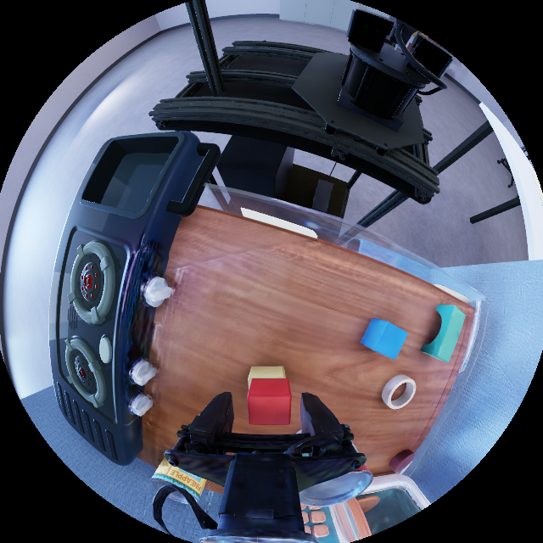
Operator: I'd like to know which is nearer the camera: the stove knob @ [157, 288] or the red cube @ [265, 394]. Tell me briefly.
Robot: I'd say the red cube.
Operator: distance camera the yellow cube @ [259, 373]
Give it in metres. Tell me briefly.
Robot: Looks like 0.153 m.
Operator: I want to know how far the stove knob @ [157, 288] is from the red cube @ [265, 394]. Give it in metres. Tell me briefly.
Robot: It's about 0.129 m.
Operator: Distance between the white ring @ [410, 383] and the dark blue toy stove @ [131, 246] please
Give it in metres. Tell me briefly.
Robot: Around 0.322 m, point to point.
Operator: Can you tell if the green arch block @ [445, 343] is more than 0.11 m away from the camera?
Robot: Yes
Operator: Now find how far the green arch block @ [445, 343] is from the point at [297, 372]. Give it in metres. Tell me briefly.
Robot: I get 0.167 m.
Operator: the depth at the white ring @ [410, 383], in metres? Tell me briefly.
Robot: Depth: 0.157 m.
